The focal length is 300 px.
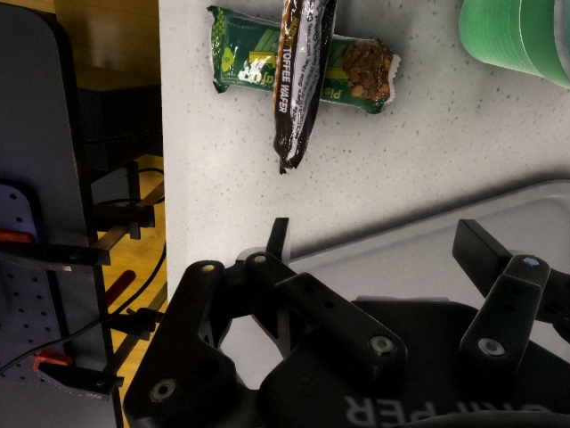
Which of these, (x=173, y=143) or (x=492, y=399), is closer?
(x=492, y=399)

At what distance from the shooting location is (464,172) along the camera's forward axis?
0.247 meters

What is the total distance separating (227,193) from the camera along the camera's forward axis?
271mm

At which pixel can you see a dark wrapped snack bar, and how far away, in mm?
[297,31], 173 mm

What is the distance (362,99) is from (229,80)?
92mm

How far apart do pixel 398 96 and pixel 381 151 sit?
0.140ft

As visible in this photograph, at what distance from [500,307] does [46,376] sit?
0.504 m

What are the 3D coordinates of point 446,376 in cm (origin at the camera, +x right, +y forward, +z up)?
(3.9, 7.0, -3.9)

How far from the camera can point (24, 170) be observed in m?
0.313

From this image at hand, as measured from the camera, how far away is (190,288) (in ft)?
0.332

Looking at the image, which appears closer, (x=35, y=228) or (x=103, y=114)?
(x=35, y=228)

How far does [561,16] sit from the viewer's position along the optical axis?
10.1cm

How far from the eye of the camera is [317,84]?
18.4 centimetres

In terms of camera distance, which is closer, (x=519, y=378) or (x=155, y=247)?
(x=519, y=378)

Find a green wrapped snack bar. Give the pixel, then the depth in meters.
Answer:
[249, 51], 0.199 meters

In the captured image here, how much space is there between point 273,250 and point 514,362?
85 mm

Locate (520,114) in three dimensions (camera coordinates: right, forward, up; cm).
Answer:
(18.3, 22.5, 7.7)

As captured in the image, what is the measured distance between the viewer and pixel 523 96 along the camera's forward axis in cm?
21.9

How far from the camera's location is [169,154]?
25.9cm
